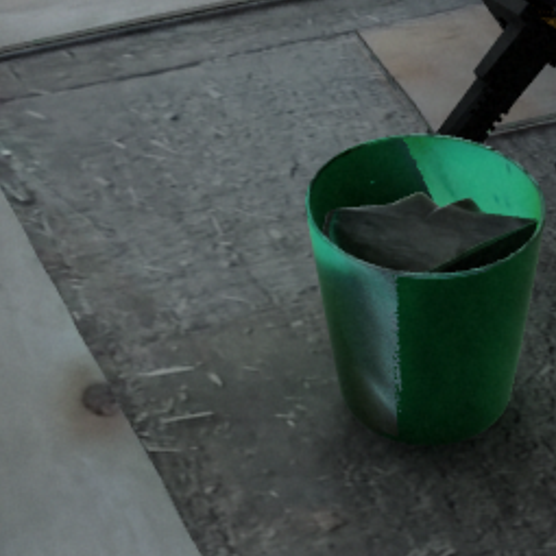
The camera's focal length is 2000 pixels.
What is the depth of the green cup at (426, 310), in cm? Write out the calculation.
Real size: about 11.0 cm
Edges: (426, 133), (426, 444)
Apparent size = 444 - 133 = 311 px
Depth = focal length * real size / apparent size = 2000 * 11.0 / 311 = 70.7 cm
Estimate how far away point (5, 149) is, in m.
0.833
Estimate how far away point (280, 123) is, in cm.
86.1
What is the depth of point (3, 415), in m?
0.702
